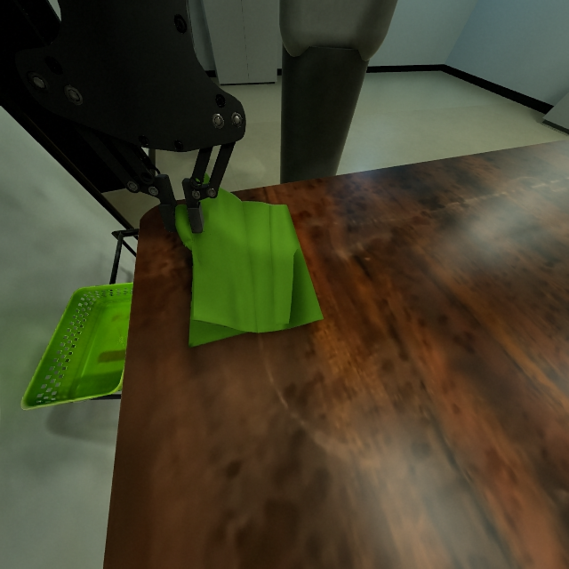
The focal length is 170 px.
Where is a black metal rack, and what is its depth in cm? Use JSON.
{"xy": [117, 233], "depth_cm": 64.7}
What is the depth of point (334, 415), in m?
0.13
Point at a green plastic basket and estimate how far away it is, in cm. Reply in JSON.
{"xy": [92, 372], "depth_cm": 41.7}
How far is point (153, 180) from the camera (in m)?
0.10
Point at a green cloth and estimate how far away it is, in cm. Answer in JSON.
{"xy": [255, 292], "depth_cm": 16.8}
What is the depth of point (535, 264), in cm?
21.4
